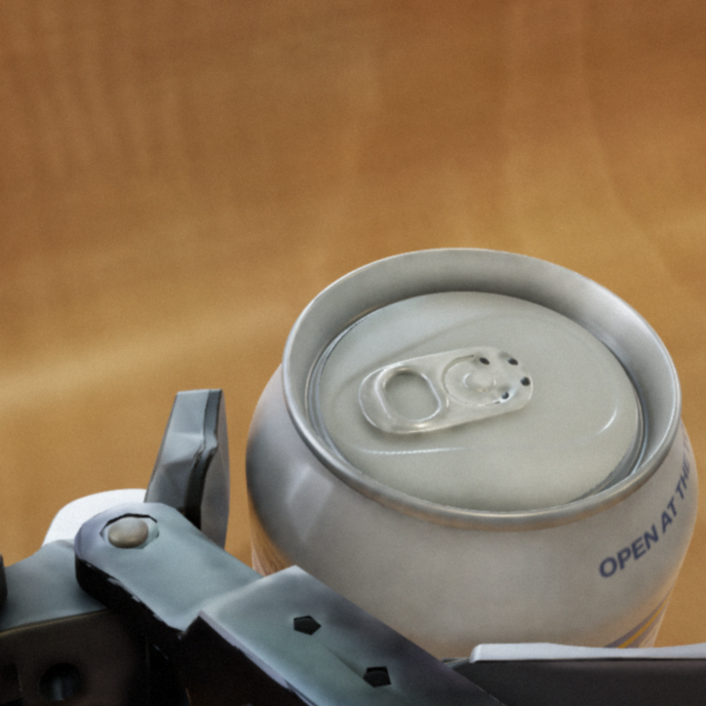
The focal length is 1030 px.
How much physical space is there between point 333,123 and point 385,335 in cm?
16.2

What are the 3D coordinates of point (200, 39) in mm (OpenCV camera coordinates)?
(-42, -85, 275)

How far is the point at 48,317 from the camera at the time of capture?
0.933 ft

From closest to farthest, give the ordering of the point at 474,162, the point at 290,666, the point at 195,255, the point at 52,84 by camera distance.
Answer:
the point at 290,666 → the point at 52,84 → the point at 195,255 → the point at 474,162

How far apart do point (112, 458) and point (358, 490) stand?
16.4cm

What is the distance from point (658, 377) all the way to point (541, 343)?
0.057 feet

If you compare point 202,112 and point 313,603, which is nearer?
point 313,603

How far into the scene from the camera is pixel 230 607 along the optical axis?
93mm

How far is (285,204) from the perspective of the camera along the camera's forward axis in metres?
0.304

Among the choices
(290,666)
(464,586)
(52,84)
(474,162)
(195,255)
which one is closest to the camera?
(290,666)

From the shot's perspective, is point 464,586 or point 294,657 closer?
point 294,657

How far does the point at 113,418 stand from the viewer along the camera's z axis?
0.283 metres

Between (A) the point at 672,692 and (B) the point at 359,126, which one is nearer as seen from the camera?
(A) the point at 672,692

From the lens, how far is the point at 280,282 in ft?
0.999

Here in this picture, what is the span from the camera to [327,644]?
88mm

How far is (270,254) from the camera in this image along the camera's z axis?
0.304 meters

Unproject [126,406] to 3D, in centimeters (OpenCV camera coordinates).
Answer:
(-6.3, 1.5, 28.5)

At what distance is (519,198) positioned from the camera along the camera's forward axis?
1.071 ft

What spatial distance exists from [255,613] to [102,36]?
209 mm

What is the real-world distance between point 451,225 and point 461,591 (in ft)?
0.672

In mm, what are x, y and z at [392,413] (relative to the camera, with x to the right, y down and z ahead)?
(5, 8, 141)

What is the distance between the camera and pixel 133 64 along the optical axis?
0.272 metres

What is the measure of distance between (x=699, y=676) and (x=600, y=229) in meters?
0.251
